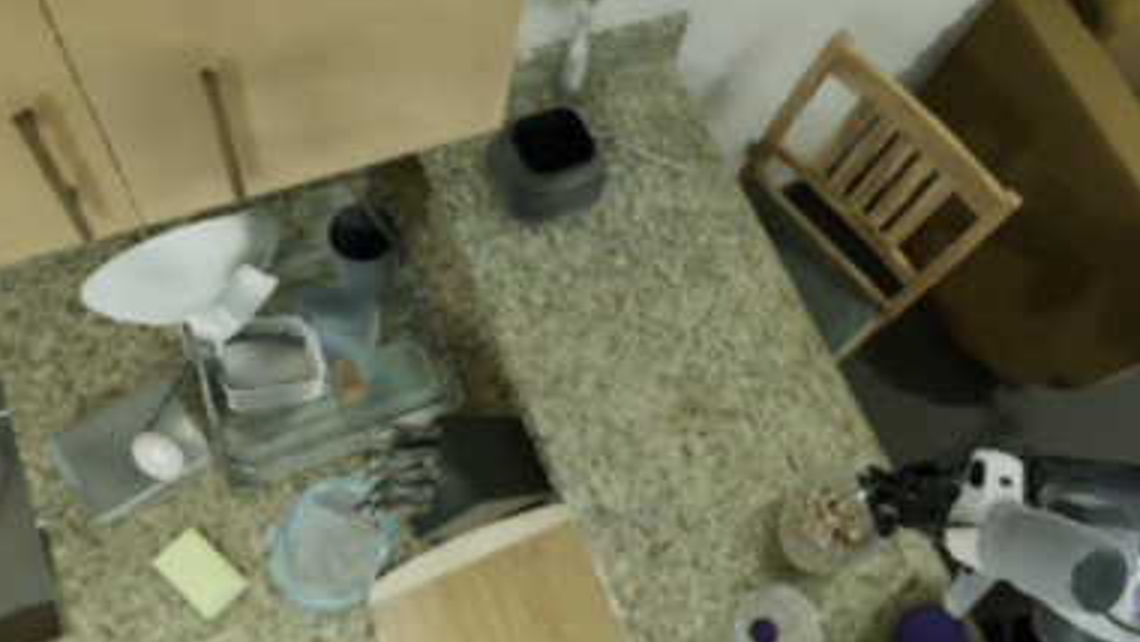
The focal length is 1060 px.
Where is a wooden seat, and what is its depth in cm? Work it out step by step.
Location: (844, 292)
Endpoints: (769, 123), (931, 284)
Span in pixels = sqrt((931 - 769)**2 + (284 - 123)**2) = 228 px
Actual span ~ 44.9 cm
Distance from the camera = focal length * actual span / span in pixels = 1060 * 44.9 / 228 = 208.7 cm
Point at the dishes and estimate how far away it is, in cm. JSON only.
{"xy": [214, 262], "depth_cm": 140.3}
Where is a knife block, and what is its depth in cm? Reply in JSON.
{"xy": [487, 451], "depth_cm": 149.4}
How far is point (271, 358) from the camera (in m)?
1.49
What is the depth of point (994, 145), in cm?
247.3
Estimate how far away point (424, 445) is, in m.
1.43
